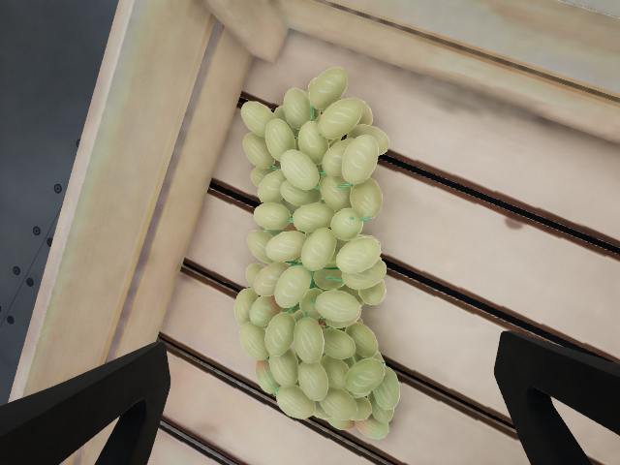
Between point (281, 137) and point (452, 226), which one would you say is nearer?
point (281, 137)

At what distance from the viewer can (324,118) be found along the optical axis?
21.8 centimetres

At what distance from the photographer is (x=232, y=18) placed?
8.48 inches

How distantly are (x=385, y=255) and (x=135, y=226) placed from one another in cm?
17.4

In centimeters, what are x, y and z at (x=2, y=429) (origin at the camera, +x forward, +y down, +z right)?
(5.1, 2.7, -4.2)

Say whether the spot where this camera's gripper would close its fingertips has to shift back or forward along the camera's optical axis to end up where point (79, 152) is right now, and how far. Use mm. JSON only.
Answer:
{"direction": "forward", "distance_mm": 79}

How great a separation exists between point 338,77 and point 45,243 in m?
0.323

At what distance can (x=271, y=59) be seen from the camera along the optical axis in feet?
0.911

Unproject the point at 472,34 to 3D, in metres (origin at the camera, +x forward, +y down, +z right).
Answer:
(0.179, -0.094, 0.077)

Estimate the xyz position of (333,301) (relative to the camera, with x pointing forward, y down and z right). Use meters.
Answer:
(0.229, 0.042, 0.014)

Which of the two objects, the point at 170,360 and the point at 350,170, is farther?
the point at 170,360

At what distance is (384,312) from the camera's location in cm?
28.7

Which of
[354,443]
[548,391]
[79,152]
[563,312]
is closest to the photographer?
[548,391]

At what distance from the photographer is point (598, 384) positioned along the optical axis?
2.62 inches

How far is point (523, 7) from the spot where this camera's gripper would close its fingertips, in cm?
14.7

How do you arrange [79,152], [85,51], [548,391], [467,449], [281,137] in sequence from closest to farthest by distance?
[548,391], [79,152], [281,137], [467,449], [85,51]

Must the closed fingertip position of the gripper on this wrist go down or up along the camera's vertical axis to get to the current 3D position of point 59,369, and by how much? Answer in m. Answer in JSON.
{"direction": "down", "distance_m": 0.048}

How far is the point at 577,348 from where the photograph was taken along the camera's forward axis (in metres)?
0.263

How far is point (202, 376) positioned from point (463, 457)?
0.219m

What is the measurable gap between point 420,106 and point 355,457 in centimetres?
27.8

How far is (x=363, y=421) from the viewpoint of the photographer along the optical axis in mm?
277

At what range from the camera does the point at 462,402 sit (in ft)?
0.934

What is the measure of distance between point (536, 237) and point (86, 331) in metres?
0.302

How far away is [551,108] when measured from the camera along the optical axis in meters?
0.230

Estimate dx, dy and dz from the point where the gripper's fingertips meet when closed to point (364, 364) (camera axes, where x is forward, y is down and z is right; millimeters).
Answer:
(140, 52, 29)

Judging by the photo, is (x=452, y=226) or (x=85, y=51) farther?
(x=85, y=51)

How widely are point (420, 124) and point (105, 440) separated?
1.197 ft
